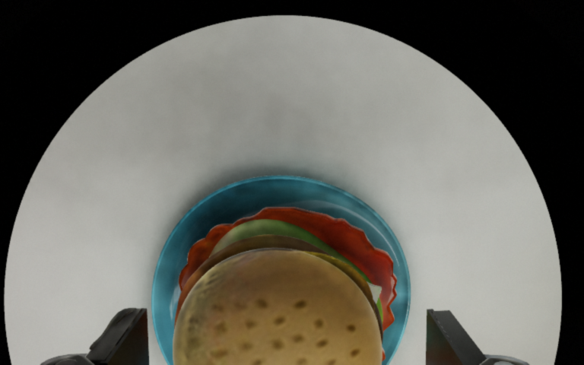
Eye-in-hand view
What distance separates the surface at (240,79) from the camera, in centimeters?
21.5 centimeters

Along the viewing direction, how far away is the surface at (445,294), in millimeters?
227 millimeters

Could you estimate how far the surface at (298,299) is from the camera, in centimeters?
16.1 centimeters

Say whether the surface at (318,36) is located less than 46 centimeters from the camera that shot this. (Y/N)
Y

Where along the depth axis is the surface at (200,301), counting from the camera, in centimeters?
16.8 centimeters

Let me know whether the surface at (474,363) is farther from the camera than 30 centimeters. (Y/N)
N

